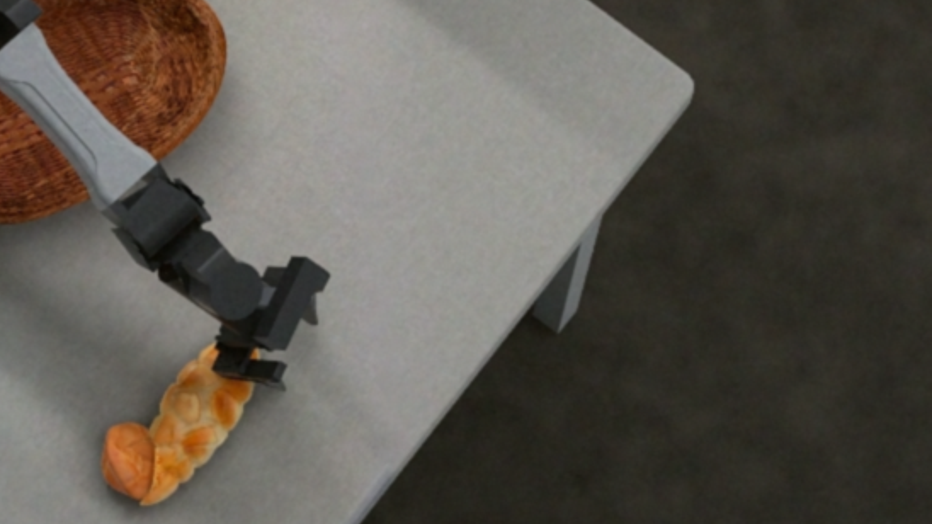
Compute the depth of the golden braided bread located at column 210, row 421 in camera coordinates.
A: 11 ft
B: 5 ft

A: 11 ft

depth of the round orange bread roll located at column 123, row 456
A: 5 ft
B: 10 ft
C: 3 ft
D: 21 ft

B: 10 ft

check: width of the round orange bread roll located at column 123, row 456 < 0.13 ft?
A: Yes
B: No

B: No

